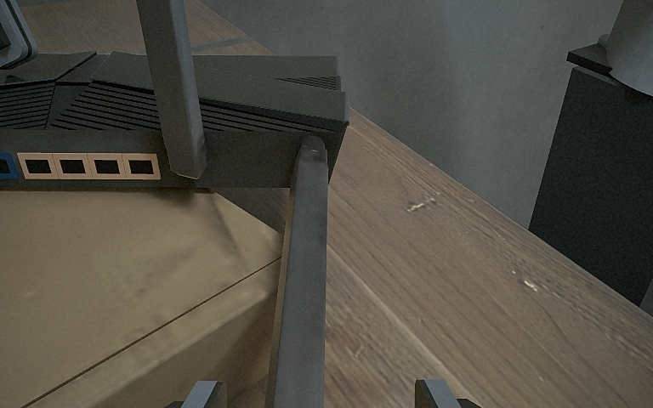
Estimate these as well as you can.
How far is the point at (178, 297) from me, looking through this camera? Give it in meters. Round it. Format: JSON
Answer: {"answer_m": 0.21}
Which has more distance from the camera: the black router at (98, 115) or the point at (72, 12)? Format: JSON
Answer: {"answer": "point at (72, 12)"}
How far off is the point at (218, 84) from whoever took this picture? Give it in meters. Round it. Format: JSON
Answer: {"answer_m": 0.28}
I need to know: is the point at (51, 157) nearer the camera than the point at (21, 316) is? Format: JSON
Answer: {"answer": false}
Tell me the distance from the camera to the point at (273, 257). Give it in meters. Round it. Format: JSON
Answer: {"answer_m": 0.23}
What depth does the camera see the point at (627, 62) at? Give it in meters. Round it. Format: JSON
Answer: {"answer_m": 0.51}
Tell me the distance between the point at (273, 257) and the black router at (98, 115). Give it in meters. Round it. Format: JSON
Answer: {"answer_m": 0.10}
